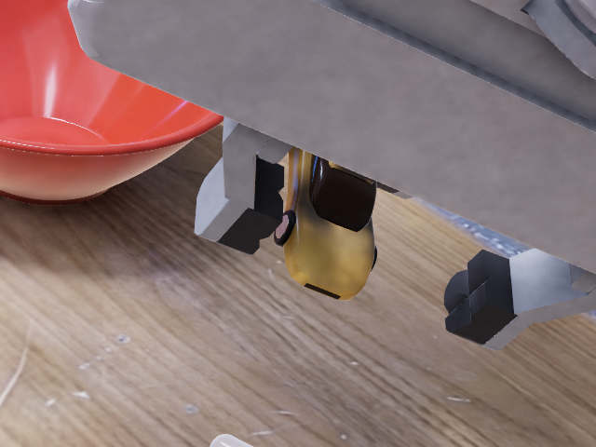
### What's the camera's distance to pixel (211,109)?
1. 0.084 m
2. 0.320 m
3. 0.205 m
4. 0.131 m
2

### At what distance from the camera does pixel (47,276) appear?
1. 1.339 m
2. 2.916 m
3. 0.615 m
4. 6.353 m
3

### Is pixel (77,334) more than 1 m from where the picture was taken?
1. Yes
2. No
2

